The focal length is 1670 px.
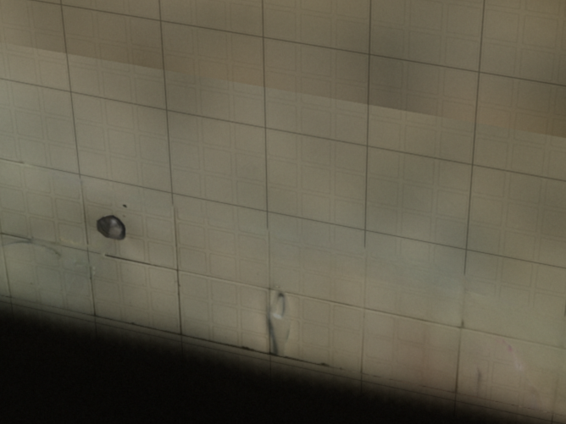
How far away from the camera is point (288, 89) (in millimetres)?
2464

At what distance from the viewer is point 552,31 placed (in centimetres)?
226.9

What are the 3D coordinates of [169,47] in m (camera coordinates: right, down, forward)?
(-0.168, -0.244, 2.487)

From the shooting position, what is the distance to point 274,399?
112.74 inches

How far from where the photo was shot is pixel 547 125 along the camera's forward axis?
236.0 cm

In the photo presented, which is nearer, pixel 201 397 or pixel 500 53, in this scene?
pixel 500 53

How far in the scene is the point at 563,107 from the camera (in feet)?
7.661

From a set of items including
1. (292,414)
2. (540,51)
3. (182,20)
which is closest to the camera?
(540,51)

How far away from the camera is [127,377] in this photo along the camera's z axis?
9.667ft

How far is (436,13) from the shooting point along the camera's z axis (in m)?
2.309

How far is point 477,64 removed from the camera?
233.7cm

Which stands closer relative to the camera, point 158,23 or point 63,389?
point 158,23

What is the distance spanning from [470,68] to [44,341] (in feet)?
3.327

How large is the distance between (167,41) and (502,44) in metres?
0.506

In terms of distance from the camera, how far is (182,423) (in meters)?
2.973

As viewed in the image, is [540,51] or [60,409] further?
[60,409]

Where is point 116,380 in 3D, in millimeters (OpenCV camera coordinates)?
(-295, 298, 2959)

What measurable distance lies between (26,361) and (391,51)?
3.329 ft

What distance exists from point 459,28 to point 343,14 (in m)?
0.167

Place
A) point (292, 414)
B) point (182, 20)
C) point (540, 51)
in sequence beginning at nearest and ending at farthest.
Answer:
1. point (540, 51)
2. point (182, 20)
3. point (292, 414)

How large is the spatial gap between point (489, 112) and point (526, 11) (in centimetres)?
17.8

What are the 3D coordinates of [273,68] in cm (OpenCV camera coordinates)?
(-1.4, -21.1, 245.0)

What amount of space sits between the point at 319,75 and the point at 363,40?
9.7 centimetres
